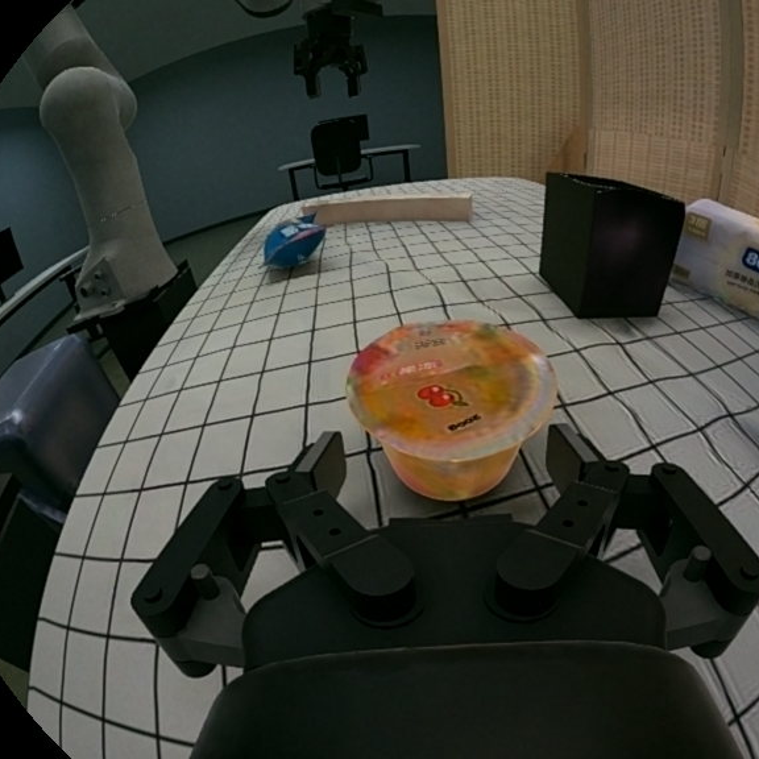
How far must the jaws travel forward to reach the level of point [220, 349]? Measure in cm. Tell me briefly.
13.7 cm.
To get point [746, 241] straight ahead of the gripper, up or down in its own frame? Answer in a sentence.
In the gripper's own frame, pointing straight at point [746, 241] requires the gripper to move up.
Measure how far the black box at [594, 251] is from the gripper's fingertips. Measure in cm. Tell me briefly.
Looks like 19.0 cm.
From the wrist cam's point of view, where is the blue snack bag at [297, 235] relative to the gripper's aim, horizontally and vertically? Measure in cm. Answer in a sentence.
Translate 17.0 cm left and 13.2 cm up.
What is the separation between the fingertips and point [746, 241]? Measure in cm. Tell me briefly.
35.9 cm from the fingertips.
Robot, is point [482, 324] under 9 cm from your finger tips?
yep
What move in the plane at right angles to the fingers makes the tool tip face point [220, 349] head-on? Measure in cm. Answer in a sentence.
Move 19.4 cm left and 1.8 cm up to align with point [220, 349].
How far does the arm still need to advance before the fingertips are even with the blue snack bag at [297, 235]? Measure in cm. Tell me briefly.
27.6 cm from the fingertips.
